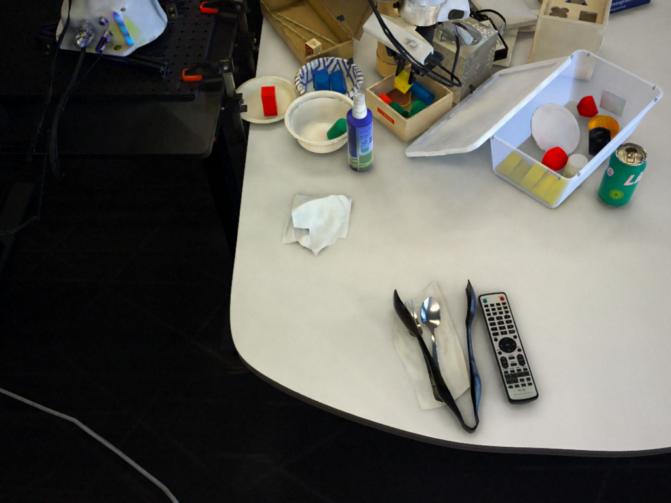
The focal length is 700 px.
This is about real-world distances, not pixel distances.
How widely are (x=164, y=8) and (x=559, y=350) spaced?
1057 millimetres

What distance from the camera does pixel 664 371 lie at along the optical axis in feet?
3.790

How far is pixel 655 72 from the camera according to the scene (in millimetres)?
1562

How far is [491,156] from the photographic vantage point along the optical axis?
1.443m

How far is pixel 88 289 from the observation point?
7.248ft

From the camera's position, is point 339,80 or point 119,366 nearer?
point 339,80

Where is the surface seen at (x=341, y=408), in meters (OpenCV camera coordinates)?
(0.009, 0.256, 1.147)

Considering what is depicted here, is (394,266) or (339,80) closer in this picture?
(394,266)

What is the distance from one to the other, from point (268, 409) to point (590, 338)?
1.016 metres

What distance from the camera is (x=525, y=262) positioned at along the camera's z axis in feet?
4.233

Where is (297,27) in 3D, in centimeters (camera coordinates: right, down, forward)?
(-9.2, -54.6, 171.3)

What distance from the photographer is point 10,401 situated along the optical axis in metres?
2.004

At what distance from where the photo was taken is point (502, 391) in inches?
45.26

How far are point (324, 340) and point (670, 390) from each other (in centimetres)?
56.9

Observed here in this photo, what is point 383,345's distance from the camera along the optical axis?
3.965ft

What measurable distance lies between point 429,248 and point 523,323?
22.3 centimetres

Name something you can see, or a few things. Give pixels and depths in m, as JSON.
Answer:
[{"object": "toy plate", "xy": [561, 128], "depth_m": 1.438}, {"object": "remote control", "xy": [521, 373], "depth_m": 1.139}, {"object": "white napkin", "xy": [316, 215], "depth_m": 1.358}]

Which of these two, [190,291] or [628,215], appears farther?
[190,291]
